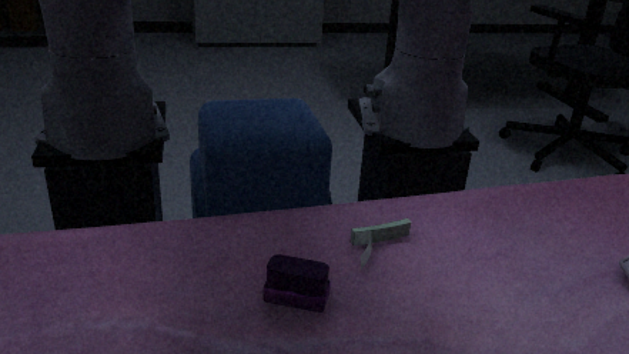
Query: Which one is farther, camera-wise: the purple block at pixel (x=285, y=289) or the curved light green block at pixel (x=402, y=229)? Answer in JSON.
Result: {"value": "curved light green block"}
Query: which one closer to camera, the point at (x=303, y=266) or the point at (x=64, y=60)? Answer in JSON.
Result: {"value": "point at (x=303, y=266)"}
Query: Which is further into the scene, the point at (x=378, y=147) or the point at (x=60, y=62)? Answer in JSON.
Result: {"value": "point at (x=378, y=147)"}
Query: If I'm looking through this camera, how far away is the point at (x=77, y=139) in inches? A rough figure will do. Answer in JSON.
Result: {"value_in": 31}
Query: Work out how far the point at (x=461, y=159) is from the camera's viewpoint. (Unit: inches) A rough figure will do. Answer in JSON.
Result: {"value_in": 36}
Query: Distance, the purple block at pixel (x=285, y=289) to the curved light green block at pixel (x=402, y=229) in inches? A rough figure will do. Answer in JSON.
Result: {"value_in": 7}
